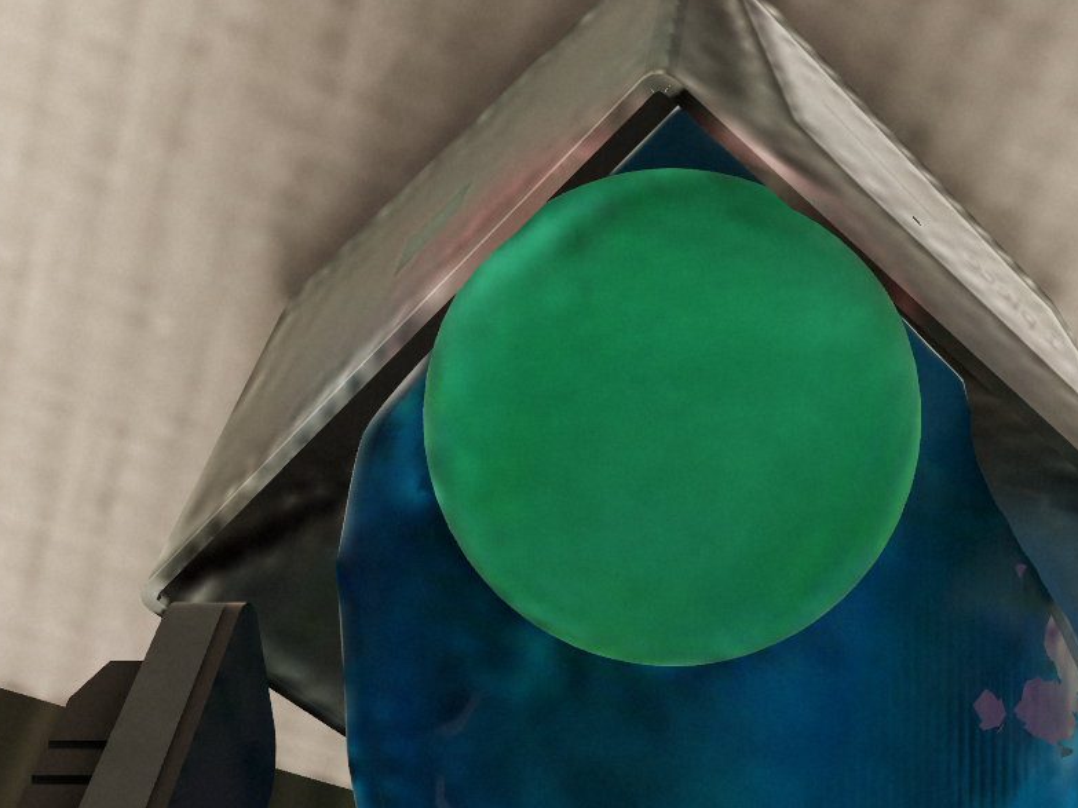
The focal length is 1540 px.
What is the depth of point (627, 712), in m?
0.216
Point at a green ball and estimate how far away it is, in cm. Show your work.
Position in the image: (653, 514)
Endpoints: (499, 246), (847, 594)
Size in pixels = √((847 − 499)² + (594 − 246)²) = 492 px
Actual size ≈ 5.7 cm
Distance = focal length × actual size / size in pixels = 1540 × 5.7 / 492 = 17.8 cm
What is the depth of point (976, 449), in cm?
26.7
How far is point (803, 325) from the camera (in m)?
0.168
